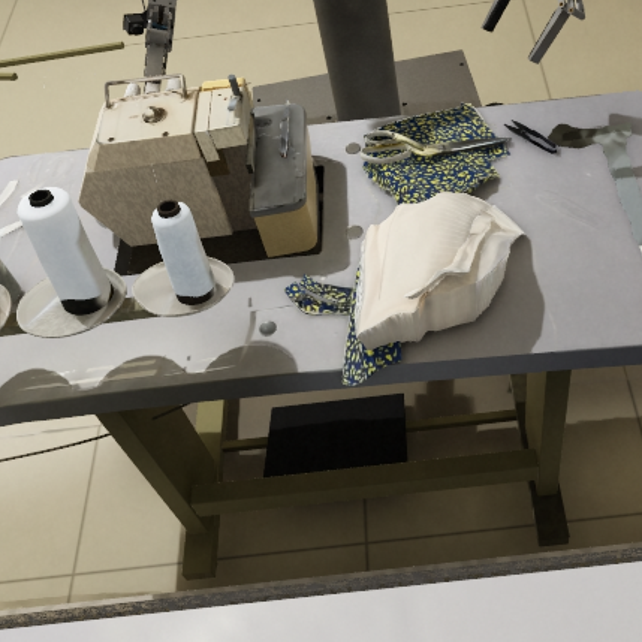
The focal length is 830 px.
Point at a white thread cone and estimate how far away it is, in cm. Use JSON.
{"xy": [77, 285], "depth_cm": 97.7}
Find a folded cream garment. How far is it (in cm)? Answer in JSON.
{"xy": [410, 273], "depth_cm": 105.6}
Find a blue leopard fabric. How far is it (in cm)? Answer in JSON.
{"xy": [353, 368], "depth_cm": 107.5}
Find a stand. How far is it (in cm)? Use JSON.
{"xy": [151, 294], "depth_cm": 102.4}
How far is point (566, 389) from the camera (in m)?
1.34
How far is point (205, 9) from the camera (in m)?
2.95
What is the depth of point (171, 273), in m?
0.97
